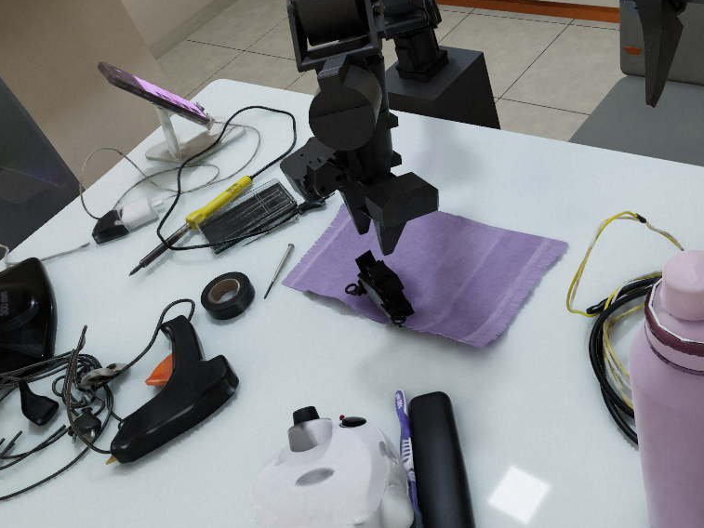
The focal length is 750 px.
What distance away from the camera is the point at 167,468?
2.680ft

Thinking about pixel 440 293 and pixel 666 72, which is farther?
pixel 440 293

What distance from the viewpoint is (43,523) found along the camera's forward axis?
821 mm

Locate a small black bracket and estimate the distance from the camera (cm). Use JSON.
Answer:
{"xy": [378, 274], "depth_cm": 82.0}

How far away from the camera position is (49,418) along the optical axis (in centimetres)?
92.0

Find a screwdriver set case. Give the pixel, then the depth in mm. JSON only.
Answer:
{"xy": [250, 208], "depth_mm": 1075}

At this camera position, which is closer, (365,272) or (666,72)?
(666,72)

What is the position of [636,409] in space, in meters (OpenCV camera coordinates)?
(0.185, 0.095, 0.472)

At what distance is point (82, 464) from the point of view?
0.862 metres

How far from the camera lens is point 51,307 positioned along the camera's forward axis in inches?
41.78

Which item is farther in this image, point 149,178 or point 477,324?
point 149,178

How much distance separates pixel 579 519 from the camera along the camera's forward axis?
624mm

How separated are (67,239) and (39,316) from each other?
19.2 centimetres

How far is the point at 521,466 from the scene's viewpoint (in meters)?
0.677

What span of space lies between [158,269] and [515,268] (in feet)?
1.658

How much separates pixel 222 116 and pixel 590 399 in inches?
33.31

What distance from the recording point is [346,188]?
0.807 meters

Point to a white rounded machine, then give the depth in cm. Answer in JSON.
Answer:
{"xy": [329, 512], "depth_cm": 61.4}

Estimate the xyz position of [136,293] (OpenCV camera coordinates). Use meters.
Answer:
(-0.288, 0.040, 1.050)

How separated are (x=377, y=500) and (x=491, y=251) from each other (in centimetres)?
36.9
